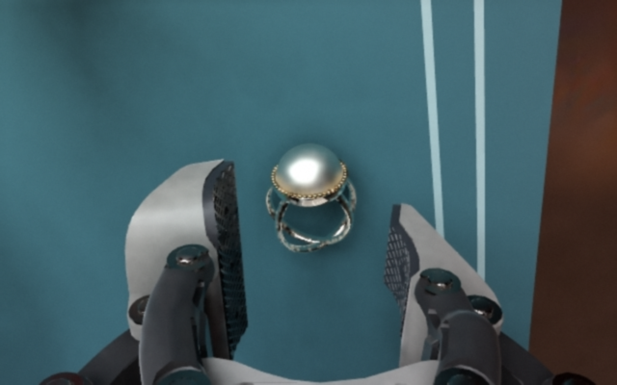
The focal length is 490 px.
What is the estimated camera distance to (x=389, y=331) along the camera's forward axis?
0.22m

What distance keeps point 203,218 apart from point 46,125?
9.1 cm

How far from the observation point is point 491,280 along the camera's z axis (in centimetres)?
20.5

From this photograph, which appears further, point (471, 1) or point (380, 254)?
point (380, 254)

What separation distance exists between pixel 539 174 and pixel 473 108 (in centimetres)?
3.8

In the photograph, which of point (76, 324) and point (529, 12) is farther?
point (76, 324)

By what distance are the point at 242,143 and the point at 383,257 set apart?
7.3cm

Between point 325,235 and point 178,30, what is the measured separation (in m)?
0.09

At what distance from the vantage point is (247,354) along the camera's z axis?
8.91 inches

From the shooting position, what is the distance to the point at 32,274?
0.660 feet

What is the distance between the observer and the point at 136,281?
11.1 centimetres

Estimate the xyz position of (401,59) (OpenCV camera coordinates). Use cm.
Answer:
(3.0, -4.3, 15.7)

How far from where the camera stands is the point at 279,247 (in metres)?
0.20

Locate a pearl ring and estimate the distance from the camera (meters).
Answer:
(303, 178), 0.152 meters

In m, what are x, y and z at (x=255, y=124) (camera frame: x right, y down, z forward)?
(-0.018, -0.023, 0.168)

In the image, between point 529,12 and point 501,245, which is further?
point 501,245

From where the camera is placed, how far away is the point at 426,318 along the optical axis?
102 mm

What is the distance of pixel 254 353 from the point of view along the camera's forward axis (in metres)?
0.23
